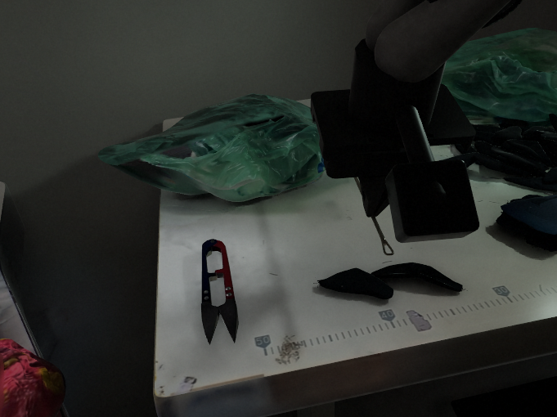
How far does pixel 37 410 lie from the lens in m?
0.307

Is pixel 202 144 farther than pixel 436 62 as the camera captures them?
Yes

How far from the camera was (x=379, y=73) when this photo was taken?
0.278m

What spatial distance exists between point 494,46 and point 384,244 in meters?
0.529

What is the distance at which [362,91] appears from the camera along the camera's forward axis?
29.4 cm

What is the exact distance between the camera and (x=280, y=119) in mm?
553

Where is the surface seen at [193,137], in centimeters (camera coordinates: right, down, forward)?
(-9.5, -7.8, 51.3)

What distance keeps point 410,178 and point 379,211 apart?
12.7 centimetres

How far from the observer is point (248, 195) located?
50.2 centimetres

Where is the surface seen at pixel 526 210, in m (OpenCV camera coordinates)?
(0.234, 0.002, 0.443)

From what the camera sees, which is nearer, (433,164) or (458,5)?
(458,5)

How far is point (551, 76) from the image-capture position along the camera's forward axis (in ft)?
1.934

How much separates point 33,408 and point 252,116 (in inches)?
14.33

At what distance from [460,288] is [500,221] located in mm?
108

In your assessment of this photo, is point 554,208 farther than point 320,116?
Yes

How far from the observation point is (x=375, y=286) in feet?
1.275

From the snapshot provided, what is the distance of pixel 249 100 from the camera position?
59.0 cm
